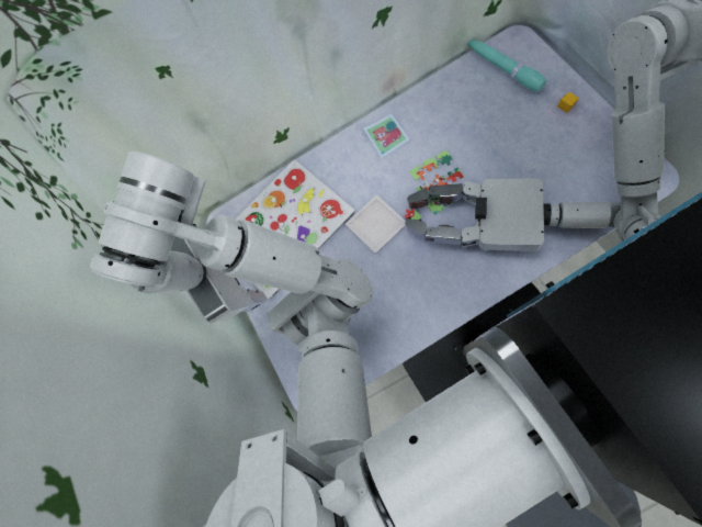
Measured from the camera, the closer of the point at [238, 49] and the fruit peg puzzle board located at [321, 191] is the point at [238, 49].
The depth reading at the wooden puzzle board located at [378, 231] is 0.950 m.
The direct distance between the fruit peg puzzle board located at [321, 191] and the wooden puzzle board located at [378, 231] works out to 0.180 m.
